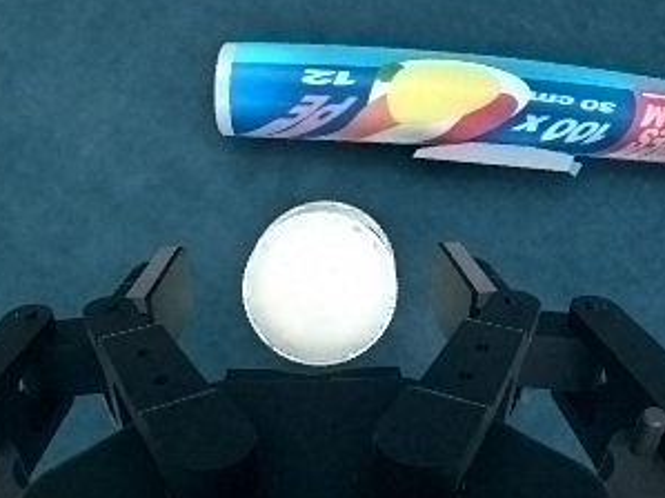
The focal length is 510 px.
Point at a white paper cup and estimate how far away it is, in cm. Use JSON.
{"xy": [336, 263], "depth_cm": 17.3}
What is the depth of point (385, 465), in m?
0.054
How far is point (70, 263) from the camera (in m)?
0.264
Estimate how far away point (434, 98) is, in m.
0.214
